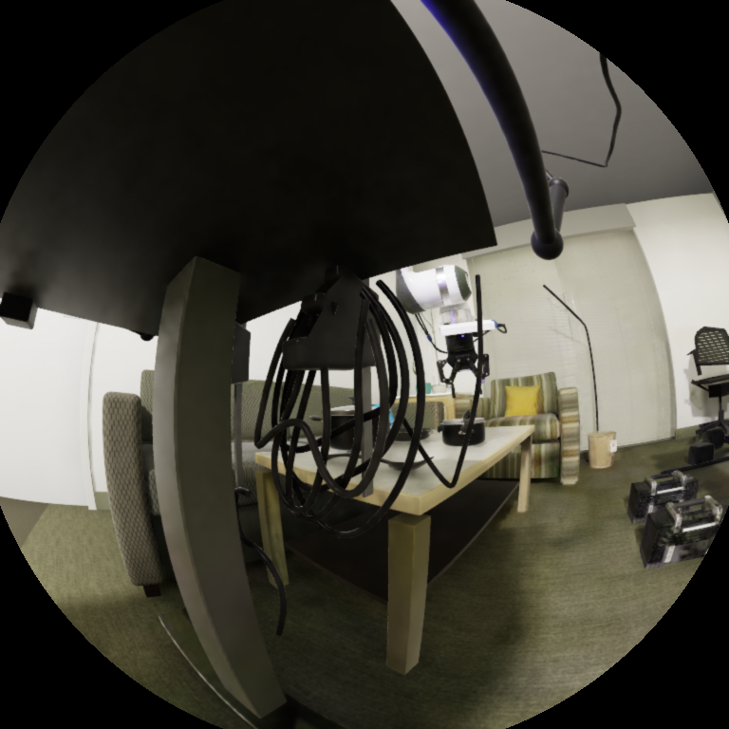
* **the surface at (401, 529) distance to camera:** 35.3 centimetres
* **the surface at (532, 523) distance to camera:** 90.7 centimetres
* **the surface at (439, 84) distance to camera:** 7.6 centimetres
* **the surface at (542, 539) distance to camera:** 74.4 centimetres
* **the surface at (471, 325) distance to camera:** 58.4 centimetres
* **the surface at (405, 215) distance to camera:** 18.6 centimetres
* **the surface at (166, 438) depth from viewpoint:** 19.5 centimetres
